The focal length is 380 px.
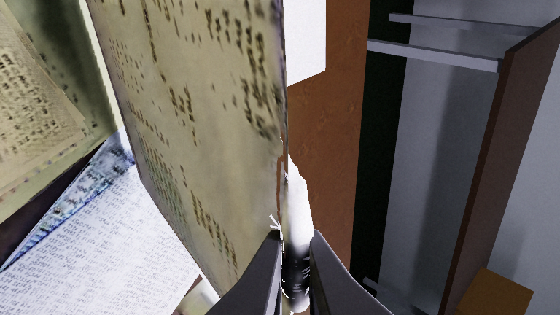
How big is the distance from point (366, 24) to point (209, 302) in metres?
0.453

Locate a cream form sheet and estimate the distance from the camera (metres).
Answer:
(76,113), 0.300 metres

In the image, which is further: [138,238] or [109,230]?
[138,238]

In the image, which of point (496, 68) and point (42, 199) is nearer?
point (42, 199)

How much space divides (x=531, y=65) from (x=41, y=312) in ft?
5.634

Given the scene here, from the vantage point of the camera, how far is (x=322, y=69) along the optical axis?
518mm

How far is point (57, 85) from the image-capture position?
28.5 cm

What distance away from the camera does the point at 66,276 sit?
0.343 meters

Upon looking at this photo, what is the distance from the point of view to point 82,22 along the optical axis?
0.934 ft

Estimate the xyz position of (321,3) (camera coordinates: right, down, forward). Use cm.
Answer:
(5.1, -19.2, 47.2)

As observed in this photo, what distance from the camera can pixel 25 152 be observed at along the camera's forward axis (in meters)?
0.282

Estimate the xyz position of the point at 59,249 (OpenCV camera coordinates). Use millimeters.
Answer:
(-192, 80, 330)

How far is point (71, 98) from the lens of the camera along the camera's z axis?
0.296 meters

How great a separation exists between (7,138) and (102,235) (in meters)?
0.126

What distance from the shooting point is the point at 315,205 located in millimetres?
627

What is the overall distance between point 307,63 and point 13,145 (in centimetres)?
33.4

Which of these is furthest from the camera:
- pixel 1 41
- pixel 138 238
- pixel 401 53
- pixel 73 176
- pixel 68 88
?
pixel 401 53

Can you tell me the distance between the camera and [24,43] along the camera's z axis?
0.262 m
